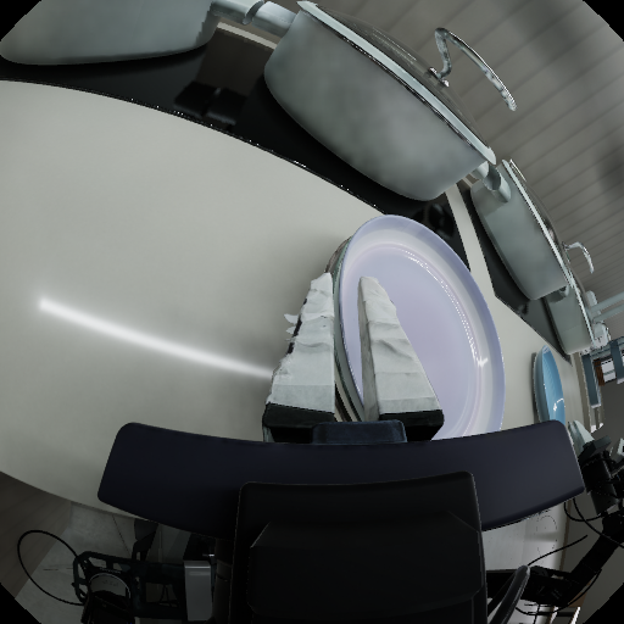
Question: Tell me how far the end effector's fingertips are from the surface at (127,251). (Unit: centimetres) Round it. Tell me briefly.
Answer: 12 centimetres in a straight line.

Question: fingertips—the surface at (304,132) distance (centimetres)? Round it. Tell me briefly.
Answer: My estimate: 22 centimetres.

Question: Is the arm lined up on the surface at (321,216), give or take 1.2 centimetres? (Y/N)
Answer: N

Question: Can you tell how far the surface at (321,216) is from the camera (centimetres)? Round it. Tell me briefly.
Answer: Around 22 centimetres.

